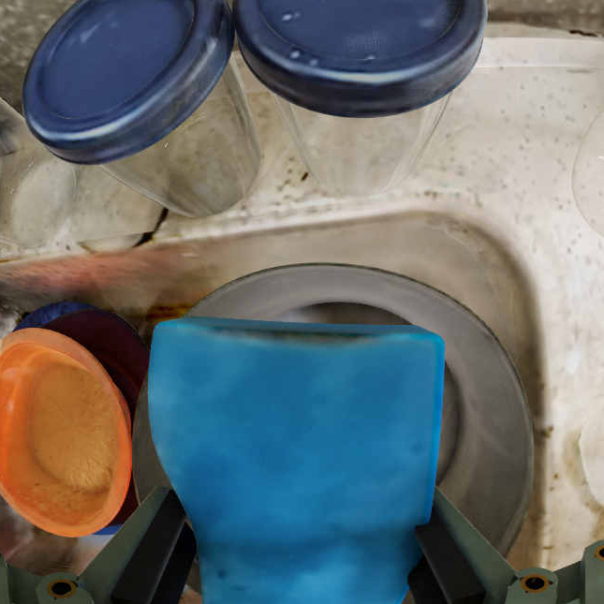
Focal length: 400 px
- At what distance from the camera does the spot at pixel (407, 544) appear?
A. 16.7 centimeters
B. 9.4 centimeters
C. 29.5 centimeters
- B
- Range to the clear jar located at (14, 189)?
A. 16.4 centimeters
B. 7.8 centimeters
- A
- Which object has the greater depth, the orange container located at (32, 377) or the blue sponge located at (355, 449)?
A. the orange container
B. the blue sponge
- A
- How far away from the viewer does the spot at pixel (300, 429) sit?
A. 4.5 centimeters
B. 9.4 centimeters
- B
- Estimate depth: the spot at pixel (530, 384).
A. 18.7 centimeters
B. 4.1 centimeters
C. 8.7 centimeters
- A
